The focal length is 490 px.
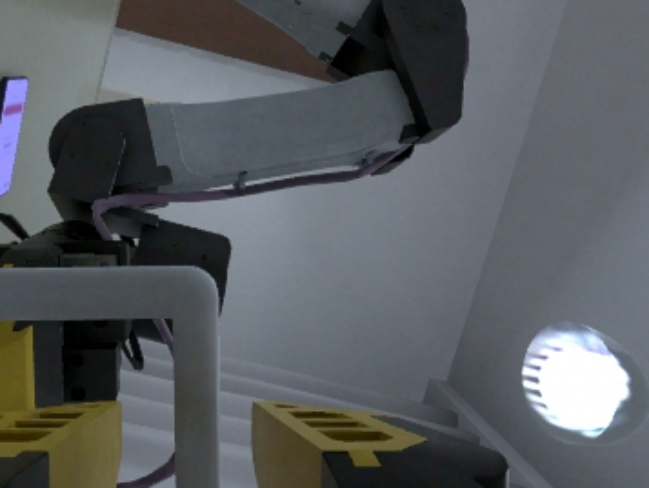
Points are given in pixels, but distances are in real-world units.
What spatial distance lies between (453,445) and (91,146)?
0.253m

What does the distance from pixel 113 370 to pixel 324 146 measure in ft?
0.660

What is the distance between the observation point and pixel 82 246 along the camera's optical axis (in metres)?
0.206

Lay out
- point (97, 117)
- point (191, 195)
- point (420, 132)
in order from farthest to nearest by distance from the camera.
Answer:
point (420, 132)
point (191, 195)
point (97, 117)

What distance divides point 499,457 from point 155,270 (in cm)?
8.4

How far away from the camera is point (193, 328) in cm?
13.0

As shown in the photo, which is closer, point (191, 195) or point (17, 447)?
point (17, 447)

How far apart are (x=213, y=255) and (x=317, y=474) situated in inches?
9.17

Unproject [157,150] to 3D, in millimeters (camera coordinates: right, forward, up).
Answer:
(-101, 288, 57)

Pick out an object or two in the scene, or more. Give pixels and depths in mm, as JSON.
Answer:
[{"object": "phone", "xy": [6, 93], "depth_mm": 482}]

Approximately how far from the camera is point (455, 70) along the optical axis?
362 mm

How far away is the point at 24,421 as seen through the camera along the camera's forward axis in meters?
0.090

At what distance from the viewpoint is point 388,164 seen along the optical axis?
403 mm

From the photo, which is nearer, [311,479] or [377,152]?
[311,479]

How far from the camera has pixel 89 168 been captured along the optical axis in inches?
10.43

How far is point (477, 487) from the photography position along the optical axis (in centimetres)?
7.5

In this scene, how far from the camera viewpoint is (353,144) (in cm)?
34.8

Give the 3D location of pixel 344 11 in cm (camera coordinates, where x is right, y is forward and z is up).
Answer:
(1.6, 36.5, 17.2)
